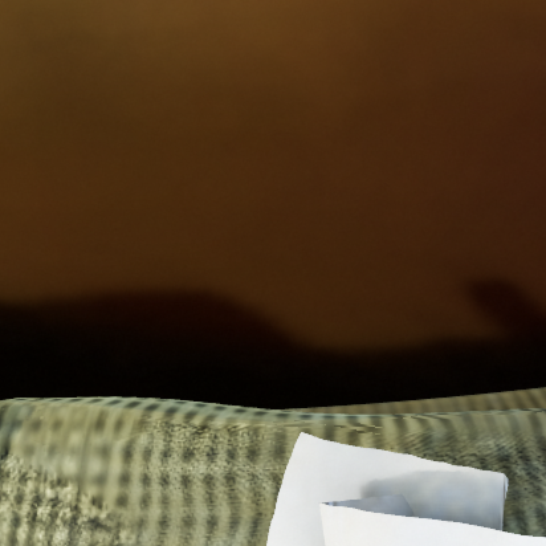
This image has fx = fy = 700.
Question: Distance from camera to the white napkin located at 361,528: does it exceed 50 mm? True or false?
Answer: True

Question: Depth comparison between the surface at 68,225 and the surface at 16,29: which is farther?
Answer: The surface at 68,225

Question: Please compute the straight-line distance between the surface at 12,256 and the white napkin located at 361,528.
Answer: 586 mm

